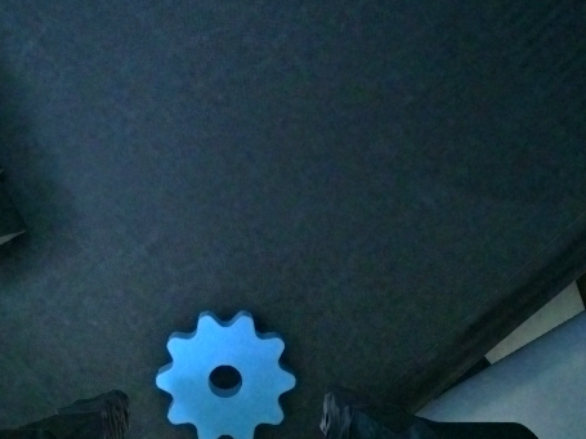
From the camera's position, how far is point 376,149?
0.204m

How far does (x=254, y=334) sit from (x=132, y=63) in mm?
112

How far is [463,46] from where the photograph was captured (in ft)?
0.674

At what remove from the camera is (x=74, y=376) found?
193 millimetres

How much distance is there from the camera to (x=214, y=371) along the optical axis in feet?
0.657

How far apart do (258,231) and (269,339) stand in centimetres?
4.1

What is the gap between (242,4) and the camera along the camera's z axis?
193 millimetres

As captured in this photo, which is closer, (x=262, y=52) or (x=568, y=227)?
(x=262, y=52)

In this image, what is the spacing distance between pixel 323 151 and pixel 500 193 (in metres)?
0.070

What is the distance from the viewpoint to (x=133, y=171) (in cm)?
19.1

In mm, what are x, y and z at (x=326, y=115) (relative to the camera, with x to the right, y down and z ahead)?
(12, -39, 200)

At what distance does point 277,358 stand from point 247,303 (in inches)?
0.94

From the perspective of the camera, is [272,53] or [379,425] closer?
[379,425]

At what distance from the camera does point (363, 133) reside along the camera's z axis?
202 mm

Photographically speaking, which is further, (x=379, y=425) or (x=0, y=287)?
(x=0, y=287)

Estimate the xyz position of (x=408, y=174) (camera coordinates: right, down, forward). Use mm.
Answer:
(43, -17, 206)

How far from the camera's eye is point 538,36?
209 mm
